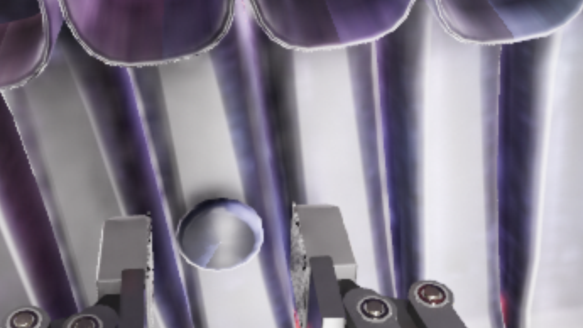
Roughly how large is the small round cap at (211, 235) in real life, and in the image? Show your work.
Real size ~ 1.7 cm
Edges: (177, 240), (261, 228)
Size in the image = sqrt((261 - 177)**2 + (240 - 228)**2) = 85 px
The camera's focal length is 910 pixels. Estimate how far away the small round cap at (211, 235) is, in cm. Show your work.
Distance from the camera = focal length * real size / size in the image = 910 * 1.7 / 85 = 18.2 cm
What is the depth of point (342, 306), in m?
0.146
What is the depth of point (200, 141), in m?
0.176
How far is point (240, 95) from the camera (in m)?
0.174
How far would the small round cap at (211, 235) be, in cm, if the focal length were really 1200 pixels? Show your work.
Distance from the camera = focal length * real size / size in the image = 1200 * 1.7 / 85 = 24.0 cm
